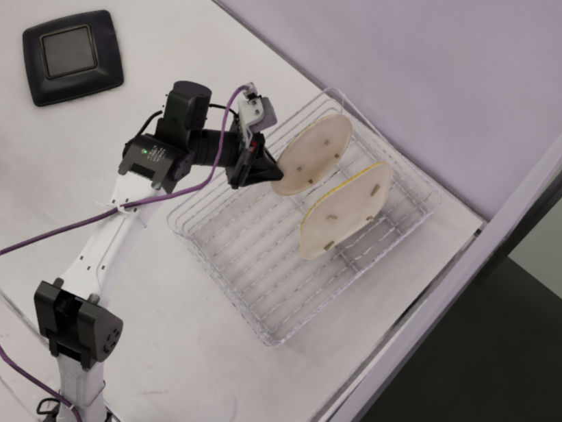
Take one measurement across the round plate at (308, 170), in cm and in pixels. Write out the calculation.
Actual span ≈ 17.9 cm
Opposite edges: (274, 192), (348, 118)
Span in the image = √((348 - 274)² + (192 - 118)²) = 105 px
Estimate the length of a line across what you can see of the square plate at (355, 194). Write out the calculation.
Actual span ≈ 20.1 cm
Opposite edges: (299, 240), (390, 179)
Span in the image = √((390 - 299)² + (240 - 179)²) = 110 px
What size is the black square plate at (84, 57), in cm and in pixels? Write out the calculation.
Actual span ≈ 19.5 cm
Opposite edges: (25, 69), (118, 45)
Span in the image = √((118 - 25)² + (69 - 45)²) = 96 px
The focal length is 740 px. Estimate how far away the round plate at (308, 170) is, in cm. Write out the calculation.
Depth = focal length · actual span / span in the image = 740 · 17.9 / 105 = 126.2 cm
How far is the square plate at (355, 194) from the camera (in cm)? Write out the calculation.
Depth = focal length · actual span / span in the image = 740 · 20.1 / 110 = 135.2 cm
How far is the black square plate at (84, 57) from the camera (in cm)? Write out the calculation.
Depth = focal length · actual span / span in the image = 740 · 19.5 / 96 = 150.3 cm
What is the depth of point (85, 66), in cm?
152.9
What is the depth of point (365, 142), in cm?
149.6
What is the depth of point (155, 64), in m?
1.561
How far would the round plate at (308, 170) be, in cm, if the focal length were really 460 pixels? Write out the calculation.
Depth = focal length · actual span / span in the image = 460 · 17.9 / 105 = 78.4 cm
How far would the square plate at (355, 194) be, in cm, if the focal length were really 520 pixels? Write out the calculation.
Depth = focal length · actual span / span in the image = 520 · 20.1 / 110 = 95.0 cm
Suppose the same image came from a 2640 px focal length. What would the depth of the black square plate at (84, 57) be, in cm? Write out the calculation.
Depth = focal length · actual span / span in the image = 2640 · 19.5 / 96 = 536.2 cm
